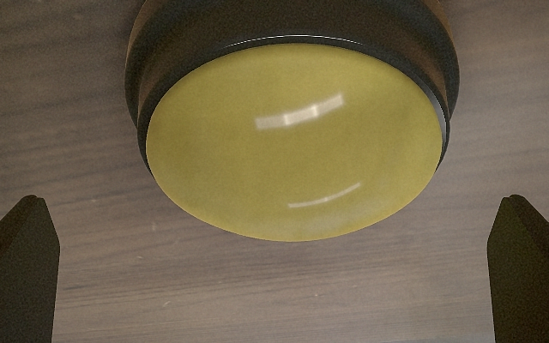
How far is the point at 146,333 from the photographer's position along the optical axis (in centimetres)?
30.9

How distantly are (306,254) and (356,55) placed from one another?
5.69 inches

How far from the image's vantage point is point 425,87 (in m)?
0.104

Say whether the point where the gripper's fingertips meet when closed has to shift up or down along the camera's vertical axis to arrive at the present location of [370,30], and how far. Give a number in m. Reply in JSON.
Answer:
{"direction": "up", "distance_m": 0.037}

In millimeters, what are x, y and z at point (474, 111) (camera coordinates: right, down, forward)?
(63, -19, 152)

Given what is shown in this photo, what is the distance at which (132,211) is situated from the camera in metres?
0.196

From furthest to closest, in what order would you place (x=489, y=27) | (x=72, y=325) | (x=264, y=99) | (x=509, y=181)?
(x=72, y=325)
(x=509, y=181)
(x=489, y=27)
(x=264, y=99)

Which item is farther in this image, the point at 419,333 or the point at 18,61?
the point at 419,333

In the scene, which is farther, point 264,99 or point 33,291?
point 264,99

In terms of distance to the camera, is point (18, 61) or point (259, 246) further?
point (259, 246)

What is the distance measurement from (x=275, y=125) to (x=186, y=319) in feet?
0.729

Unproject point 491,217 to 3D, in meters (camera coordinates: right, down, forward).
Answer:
(0.090, 0.019, 0.201)

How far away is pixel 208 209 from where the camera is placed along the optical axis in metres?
0.120

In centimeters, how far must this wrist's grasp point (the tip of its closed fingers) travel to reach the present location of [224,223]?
4.6

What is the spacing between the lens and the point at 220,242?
0.217m

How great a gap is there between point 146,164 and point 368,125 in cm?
5.8

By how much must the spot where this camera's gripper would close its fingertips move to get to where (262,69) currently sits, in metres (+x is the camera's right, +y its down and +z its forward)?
(-0.002, -0.028, 0.012)

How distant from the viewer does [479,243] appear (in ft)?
0.717

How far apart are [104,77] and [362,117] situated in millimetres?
81

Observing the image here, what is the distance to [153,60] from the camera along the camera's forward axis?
110 mm

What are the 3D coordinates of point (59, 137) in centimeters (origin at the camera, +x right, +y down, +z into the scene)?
(-7.1, -1.1, 16.1)

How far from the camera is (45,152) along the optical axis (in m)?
0.166

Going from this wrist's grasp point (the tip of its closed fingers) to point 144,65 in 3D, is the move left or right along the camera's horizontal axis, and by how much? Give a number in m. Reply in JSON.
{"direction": "left", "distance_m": 0.031}

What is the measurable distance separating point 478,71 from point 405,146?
5.0cm

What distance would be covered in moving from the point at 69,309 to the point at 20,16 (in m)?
0.200

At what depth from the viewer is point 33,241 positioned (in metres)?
0.074

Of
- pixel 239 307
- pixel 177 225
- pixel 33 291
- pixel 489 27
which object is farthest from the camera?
pixel 239 307
